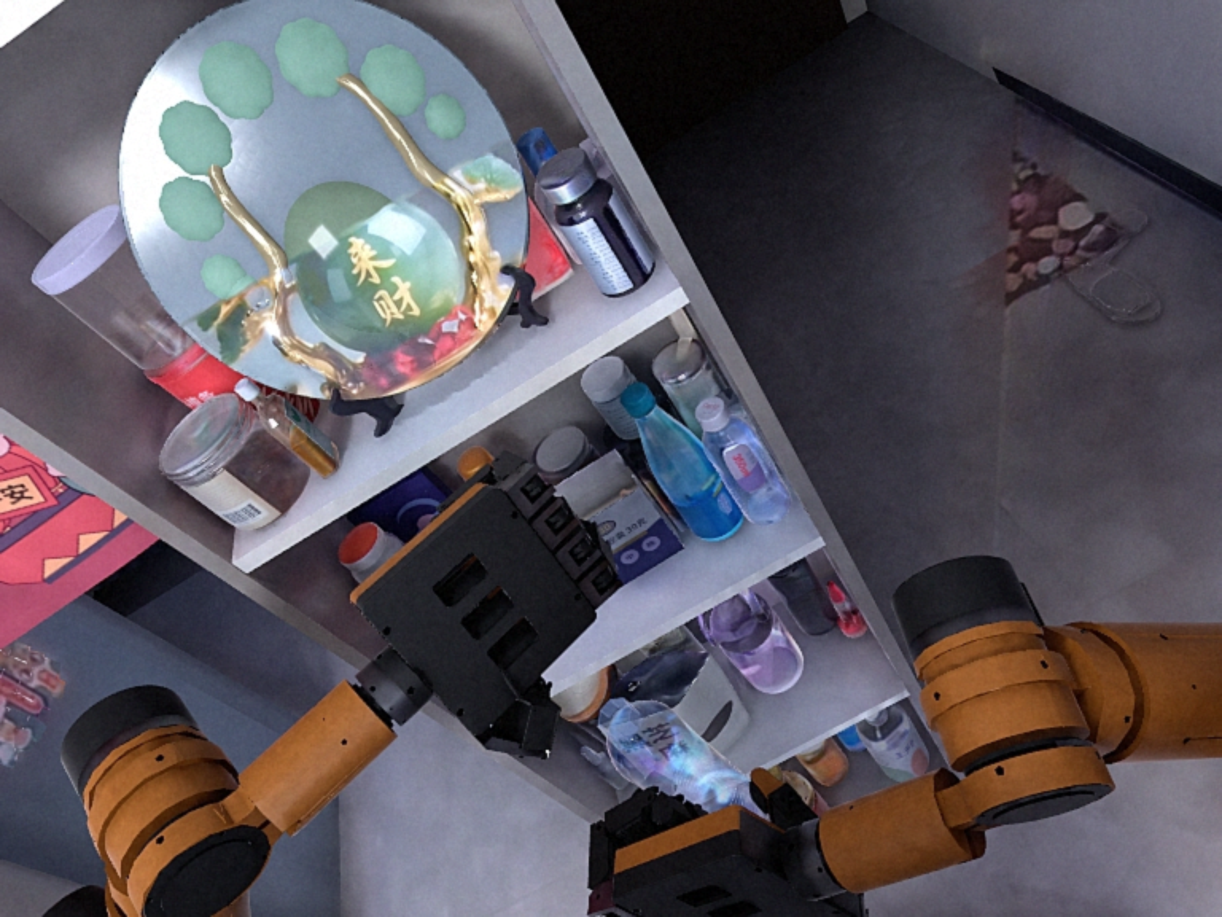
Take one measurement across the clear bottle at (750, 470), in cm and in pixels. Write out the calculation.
True size ≈ 5.5 cm
Endpoints: (725, 485), (771, 458)
Apparent size = √((771 - 725)² + (485 - 458)²) = 53 px
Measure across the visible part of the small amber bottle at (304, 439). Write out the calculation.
True size ≈ 9.2 cm
Endpoints: (256, 396), (338, 471)
Apparent size = √((338 - 256)² + (471 - 396)²) = 111 px
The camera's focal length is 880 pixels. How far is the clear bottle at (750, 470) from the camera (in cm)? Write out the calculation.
Distance from the camera = focal length · true size / apparent size = 880 · 5.5 / 53 = 91.3 cm
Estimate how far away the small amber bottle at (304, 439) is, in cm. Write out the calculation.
Distance from the camera = focal length · true size / apparent size = 880 · 9.2 / 111 = 72.9 cm
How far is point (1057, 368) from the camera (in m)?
1.948
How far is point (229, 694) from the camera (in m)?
2.009
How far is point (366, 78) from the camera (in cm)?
63.5
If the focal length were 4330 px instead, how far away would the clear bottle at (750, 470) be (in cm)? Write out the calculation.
Distance from the camera = focal length · true size / apparent size = 4330 · 5.5 / 53 = 449.3 cm
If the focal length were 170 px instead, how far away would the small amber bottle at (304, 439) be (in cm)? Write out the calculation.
Distance from the camera = focal length · true size / apparent size = 170 · 9.2 / 111 = 14.1 cm
